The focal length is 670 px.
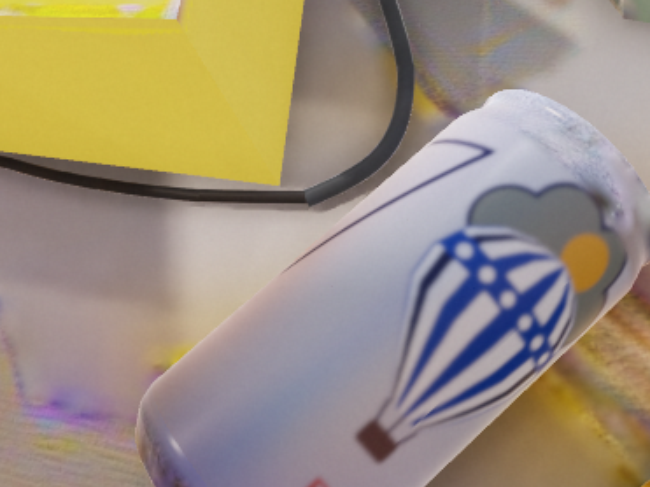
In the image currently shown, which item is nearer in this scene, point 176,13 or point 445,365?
point 445,365

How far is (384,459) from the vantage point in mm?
129

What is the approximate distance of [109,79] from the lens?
0.608 feet

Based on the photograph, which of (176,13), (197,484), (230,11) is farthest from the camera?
(230,11)

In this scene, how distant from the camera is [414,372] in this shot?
0.13m

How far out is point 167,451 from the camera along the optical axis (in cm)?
12.9

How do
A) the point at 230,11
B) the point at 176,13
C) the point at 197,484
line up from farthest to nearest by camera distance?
the point at 230,11, the point at 176,13, the point at 197,484

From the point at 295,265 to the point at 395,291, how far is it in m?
0.03

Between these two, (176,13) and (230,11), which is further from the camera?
(230,11)

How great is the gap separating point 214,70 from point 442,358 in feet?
0.32

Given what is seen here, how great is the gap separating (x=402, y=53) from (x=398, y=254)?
10.2 centimetres

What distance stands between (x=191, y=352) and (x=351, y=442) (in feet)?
0.14

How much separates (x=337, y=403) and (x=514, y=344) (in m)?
0.04

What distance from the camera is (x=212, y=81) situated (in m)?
0.18

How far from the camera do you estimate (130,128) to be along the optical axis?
20.3cm

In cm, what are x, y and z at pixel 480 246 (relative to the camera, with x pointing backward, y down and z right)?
(-13.2, 0.1, 3.1)

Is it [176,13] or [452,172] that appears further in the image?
[176,13]

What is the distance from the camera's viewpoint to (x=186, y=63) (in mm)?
173

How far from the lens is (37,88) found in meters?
0.20

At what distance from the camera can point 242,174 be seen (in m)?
0.21

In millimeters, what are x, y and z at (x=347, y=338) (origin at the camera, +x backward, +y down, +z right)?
(-130, 19, 5)

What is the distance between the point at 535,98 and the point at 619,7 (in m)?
0.09

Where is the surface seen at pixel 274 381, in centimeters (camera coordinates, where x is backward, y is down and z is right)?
(-12.9, 2.7, -1.0)
